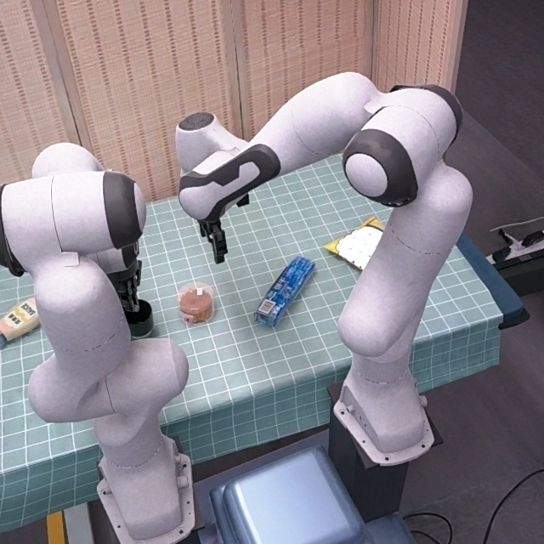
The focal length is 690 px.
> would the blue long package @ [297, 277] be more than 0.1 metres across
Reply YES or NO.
NO
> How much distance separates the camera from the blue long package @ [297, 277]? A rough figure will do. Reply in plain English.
Relative to the camera, the blue long package @ [297, 277] sits at a depth of 1.7 metres.
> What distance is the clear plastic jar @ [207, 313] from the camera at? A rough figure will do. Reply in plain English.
The distance between the camera and the clear plastic jar @ [207, 313] comes out to 1.6 metres.
